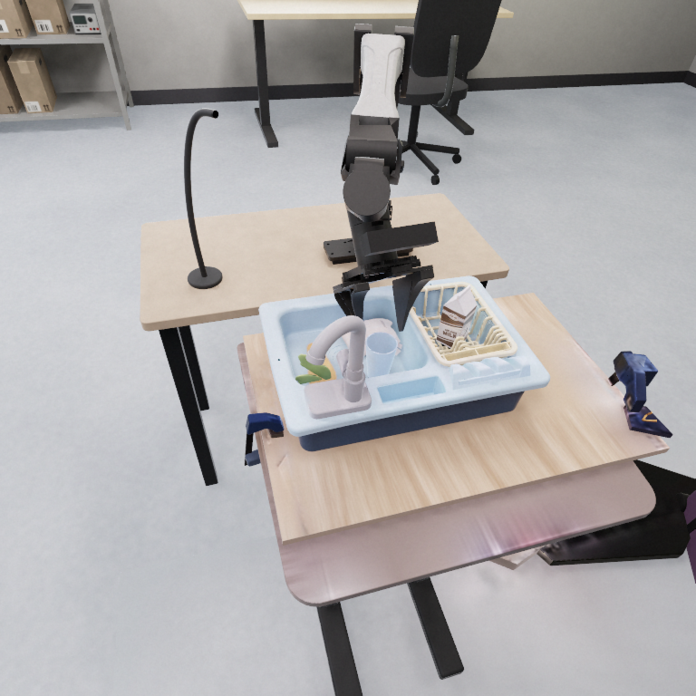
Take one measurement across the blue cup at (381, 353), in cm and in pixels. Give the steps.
True span: about 4.3 cm
Edge pixels: (366, 355), (395, 353)
Span in pixels = sqrt((395 - 366)^2 + (355 - 353)^2) = 29 px
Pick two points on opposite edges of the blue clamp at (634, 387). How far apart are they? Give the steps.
True span: about 13.1 cm
Edge pixels: (626, 350), (646, 433)
Span in pixels = sqrt((646 - 626)^2 + (433 - 350)^2) = 85 px
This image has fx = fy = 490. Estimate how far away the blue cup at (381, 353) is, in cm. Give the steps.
Depth = focal length * true span / span in pixels = 490 * 4.3 / 29 = 72.7 cm
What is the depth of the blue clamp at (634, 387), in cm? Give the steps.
Depth = focal length * true span / span in pixels = 490 * 13.1 / 85 = 75.5 cm
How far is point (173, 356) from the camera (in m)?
1.06
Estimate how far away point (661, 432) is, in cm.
74.7
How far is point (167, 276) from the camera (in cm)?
103.6
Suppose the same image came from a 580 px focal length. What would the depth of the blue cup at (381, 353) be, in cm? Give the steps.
Depth = focal length * true span / span in pixels = 580 * 4.3 / 29 = 86.0 cm
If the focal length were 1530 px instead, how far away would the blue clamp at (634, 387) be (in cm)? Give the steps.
Depth = focal length * true span / span in pixels = 1530 * 13.1 / 85 = 235.8 cm
